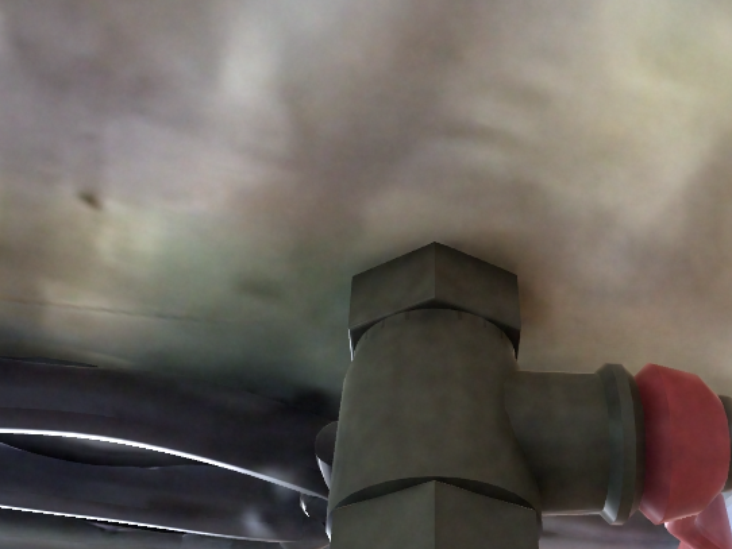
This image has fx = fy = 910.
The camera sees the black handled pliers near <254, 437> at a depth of 16 centimetres.
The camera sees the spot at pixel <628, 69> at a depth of 11 centimetres.
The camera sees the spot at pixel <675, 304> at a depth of 14 centimetres.
